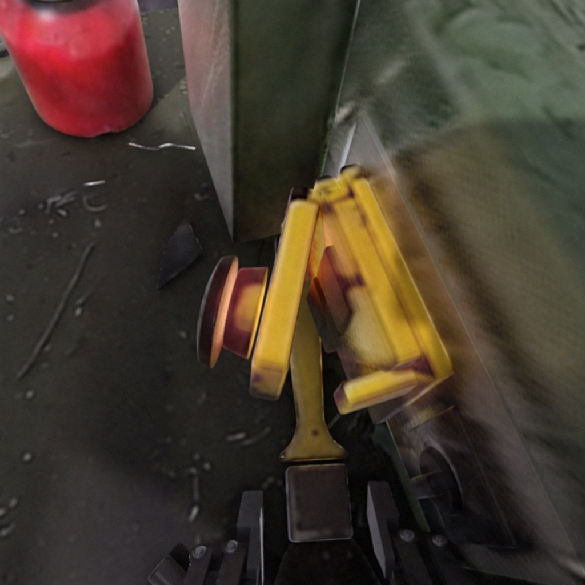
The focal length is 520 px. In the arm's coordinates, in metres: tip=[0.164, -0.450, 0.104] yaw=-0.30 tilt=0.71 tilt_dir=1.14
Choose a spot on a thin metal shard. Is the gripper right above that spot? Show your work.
Thin metal shard: pixel (182, 251)
Going straight down, the gripper lands at: (312, 506)
Error right in the image ≈ -0.059 m
Error up in the image ≈ 0.117 m
Image right, in the arm's axes = (cos(yaw), sin(yaw)) = (cos(-0.30), sin(-0.30)) = (0.955, -0.296)
Image up, in the arm's axes = (-sin(yaw), cos(yaw)) = (0.296, 0.955)
Move = error right × image right + error up × image up = -0.059 × (0.955, -0.296) + 0.117 × (0.296, 0.955) = (-0.022, 0.129) m
New position = tip + move = (0.164, -0.450) + (-0.022, 0.129) = (0.142, -0.321) m
Length of the move = √((-0.022)² + 0.129²) = 0.131 m
Lined up (within 0.02 m)? 0.131 ≥ 0.02, so no
